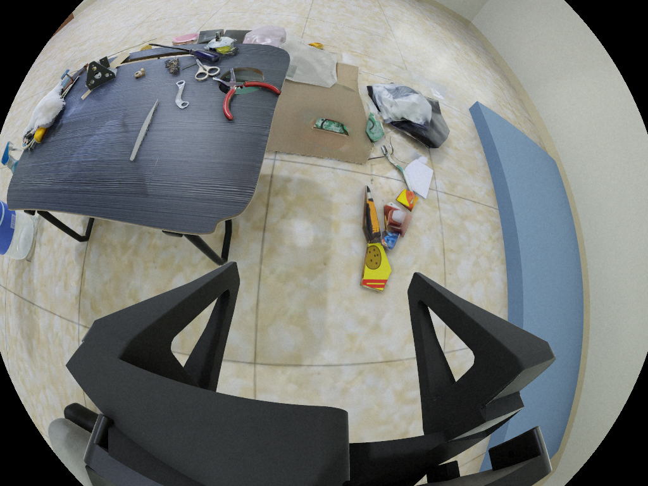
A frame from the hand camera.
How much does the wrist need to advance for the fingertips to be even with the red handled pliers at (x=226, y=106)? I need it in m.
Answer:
0.243 m
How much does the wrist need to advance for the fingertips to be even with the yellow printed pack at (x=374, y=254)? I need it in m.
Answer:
0.359 m
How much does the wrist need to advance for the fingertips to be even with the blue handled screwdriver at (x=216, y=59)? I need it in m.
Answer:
0.326 m
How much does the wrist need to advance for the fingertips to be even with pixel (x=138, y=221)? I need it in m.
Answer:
0.106 m
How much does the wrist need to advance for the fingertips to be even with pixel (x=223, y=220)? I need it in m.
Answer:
0.135 m
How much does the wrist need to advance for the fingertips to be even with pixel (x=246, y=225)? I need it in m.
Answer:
0.354 m
